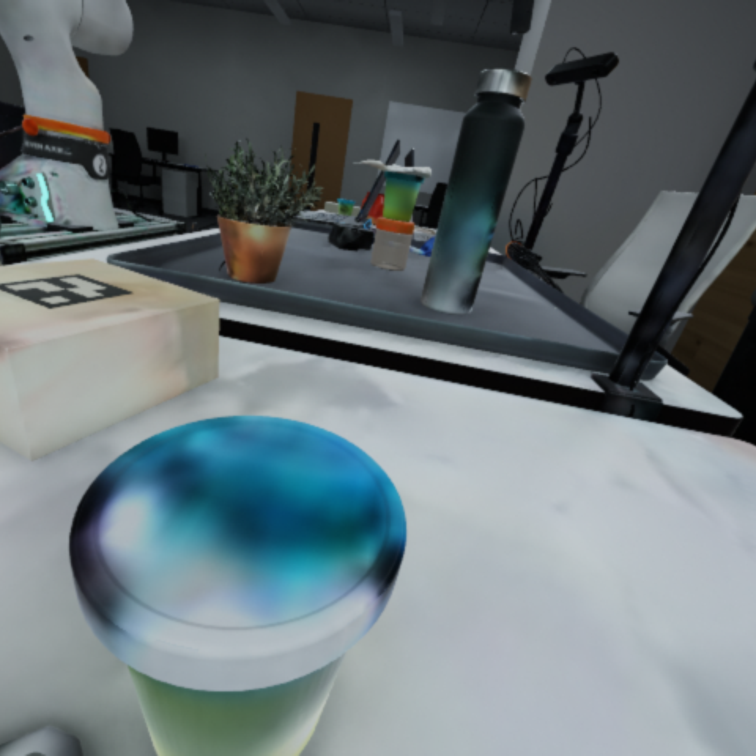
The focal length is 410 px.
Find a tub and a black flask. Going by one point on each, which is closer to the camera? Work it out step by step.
Tub: at (403, 194), depth ≈ 72.7 cm
Black flask: at (466, 216), depth ≈ 49.1 cm
Depths: 49.1 < 72.7
Answer: black flask
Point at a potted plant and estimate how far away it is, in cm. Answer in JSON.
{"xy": [252, 224], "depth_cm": 48.9}
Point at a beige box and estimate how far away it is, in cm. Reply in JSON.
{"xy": [118, 345], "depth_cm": 22.5}
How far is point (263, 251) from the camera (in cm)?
51.2
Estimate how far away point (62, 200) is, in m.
0.704
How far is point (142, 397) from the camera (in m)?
0.251
